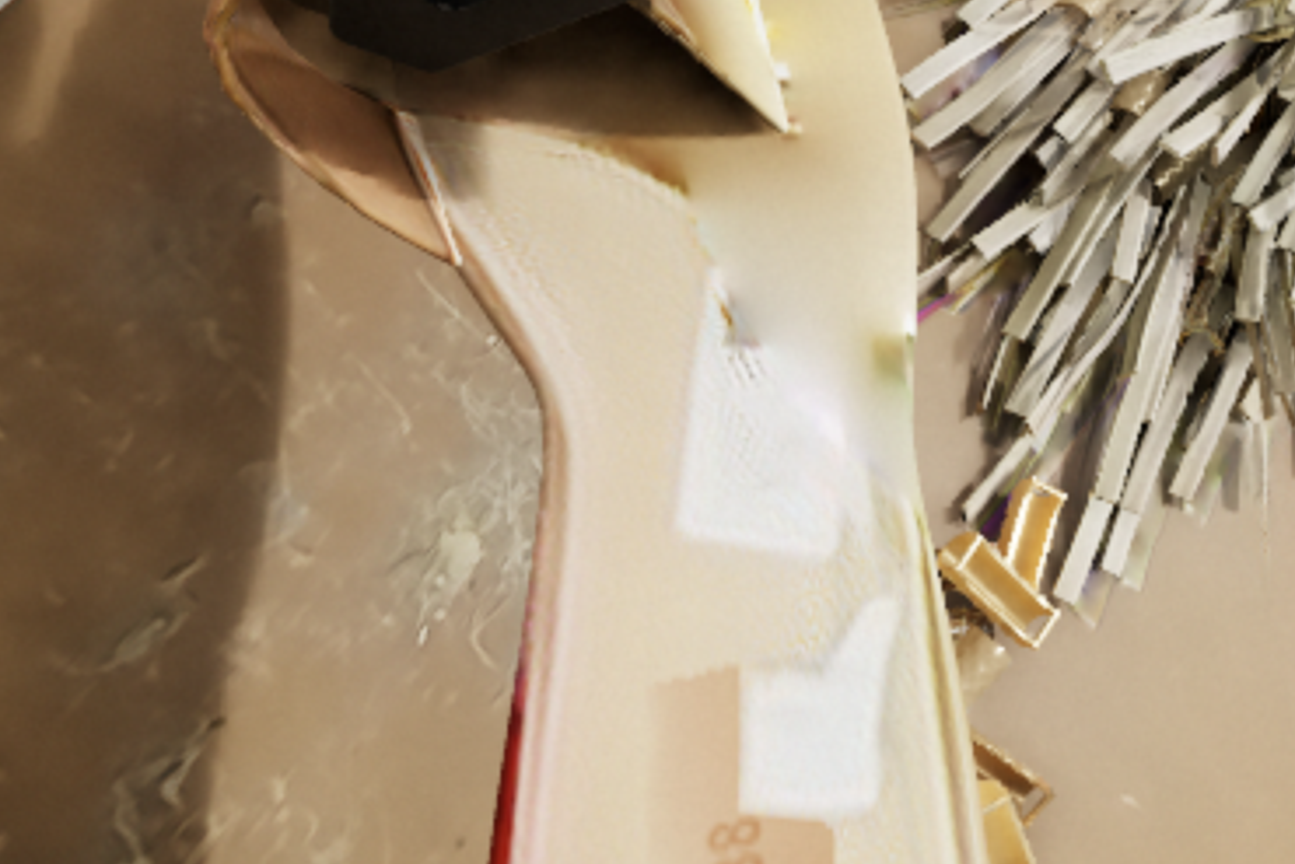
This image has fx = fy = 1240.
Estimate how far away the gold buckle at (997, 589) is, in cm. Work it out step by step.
Actual size ~ 3.6 cm
Opposite edges: (948, 543), (1046, 635)
Size in pixels = sqrt((1046 - 948)**2 + (635 - 543)**2) = 134 px
Depth = focal length * actual size / size in pixels = 1240 * 3.6 / 134 = 33.3 cm
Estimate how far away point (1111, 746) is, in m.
0.370
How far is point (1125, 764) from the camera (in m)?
0.371
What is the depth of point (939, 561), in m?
0.331
